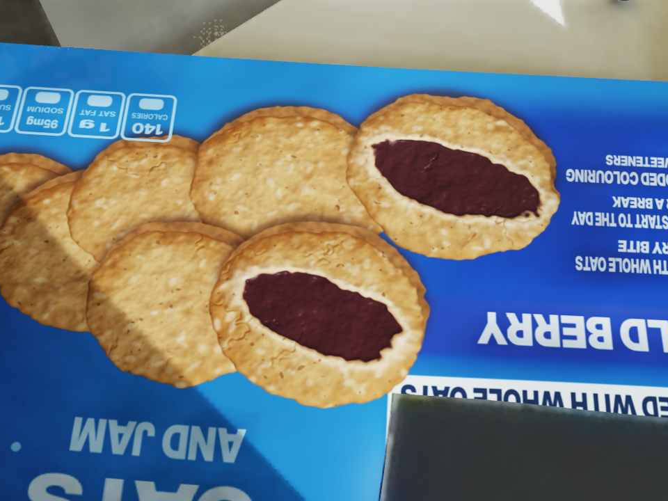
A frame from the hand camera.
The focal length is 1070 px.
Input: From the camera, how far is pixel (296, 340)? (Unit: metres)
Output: The distance from the camera to pixel (296, 340) is 0.201 m.
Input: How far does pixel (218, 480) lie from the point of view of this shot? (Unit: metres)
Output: Along the camera's viewing axis, pixel (218, 480) is 0.187 m out.
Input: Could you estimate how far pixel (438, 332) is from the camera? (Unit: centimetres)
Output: From the lens, pixel (438, 332) is about 20.2 cm away.
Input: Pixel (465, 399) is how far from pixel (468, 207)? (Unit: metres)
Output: The 3D distance between pixel (468, 207) and pixel (465, 399) comes to 0.044 m.
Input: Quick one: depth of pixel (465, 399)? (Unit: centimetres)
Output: Pixel (465, 399) appears at a camera distance of 19.4 cm.
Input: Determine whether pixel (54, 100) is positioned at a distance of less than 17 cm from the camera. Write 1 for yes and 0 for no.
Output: 0
